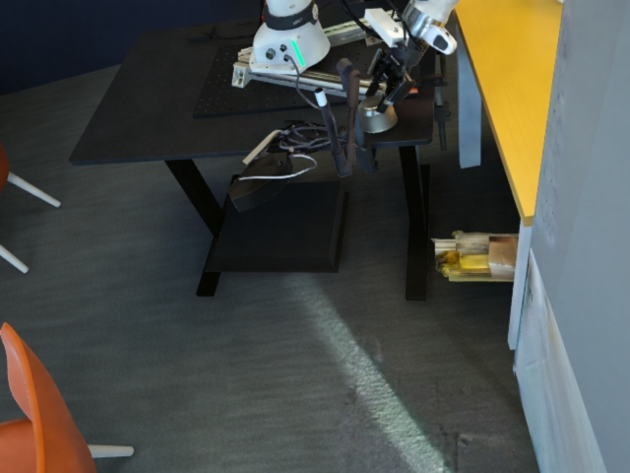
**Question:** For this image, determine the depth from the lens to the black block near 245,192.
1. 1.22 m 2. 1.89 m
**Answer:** 1

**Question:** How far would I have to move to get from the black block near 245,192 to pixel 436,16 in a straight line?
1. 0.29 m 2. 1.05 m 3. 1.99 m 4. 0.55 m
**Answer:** 4

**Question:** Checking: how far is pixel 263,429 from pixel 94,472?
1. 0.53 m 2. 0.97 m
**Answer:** 1

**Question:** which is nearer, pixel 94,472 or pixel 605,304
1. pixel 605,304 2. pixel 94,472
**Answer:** 1

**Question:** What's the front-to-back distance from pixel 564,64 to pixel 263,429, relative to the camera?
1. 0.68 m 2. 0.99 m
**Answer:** 2

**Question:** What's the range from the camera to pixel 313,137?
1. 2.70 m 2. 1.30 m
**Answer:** 2

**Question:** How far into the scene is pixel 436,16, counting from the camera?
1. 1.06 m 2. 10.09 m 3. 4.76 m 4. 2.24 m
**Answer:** 1

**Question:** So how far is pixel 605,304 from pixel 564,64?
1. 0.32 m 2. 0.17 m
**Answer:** 1

